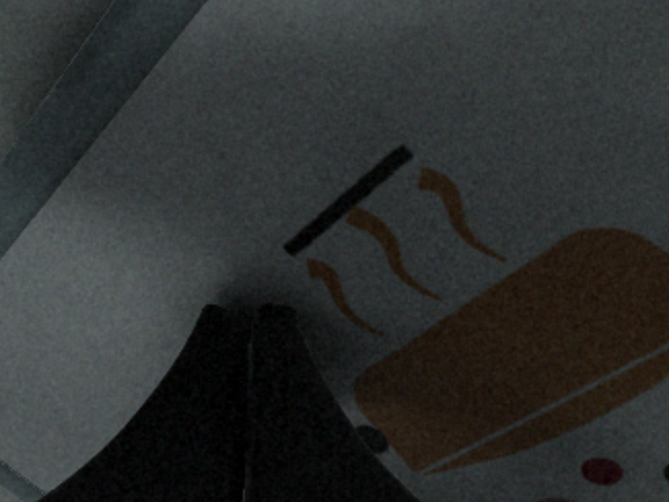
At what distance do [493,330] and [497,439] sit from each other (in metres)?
0.022

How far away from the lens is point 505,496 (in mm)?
150

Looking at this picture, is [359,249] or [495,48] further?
[359,249]

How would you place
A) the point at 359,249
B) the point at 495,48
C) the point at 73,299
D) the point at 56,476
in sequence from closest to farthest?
the point at 495,48
the point at 359,249
the point at 73,299
the point at 56,476

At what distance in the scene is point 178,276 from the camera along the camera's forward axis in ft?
0.461

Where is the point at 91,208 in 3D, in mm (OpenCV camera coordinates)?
(-38, -7, 137)

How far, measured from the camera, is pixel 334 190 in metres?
0.124

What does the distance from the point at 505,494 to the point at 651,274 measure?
5.0 cm

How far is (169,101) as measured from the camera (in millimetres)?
123

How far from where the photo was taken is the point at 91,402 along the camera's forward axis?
163 millimetres

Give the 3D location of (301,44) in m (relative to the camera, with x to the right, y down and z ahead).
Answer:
(-0.004, -0.026, 0.113)

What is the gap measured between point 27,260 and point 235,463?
0.181 ft

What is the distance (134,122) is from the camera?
0.413 feet

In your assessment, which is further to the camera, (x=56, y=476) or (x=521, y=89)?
(x=56, y=476)

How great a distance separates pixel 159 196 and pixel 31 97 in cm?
2.9

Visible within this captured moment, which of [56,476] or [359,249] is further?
[56,476]

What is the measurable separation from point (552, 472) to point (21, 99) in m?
0.105

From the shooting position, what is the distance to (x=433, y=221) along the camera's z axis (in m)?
0.123

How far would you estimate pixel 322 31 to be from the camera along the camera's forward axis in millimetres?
112

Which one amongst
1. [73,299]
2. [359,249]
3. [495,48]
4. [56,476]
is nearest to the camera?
[495,48]

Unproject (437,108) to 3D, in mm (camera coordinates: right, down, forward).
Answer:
(13, -18, 114)

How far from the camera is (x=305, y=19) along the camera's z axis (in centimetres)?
11.1
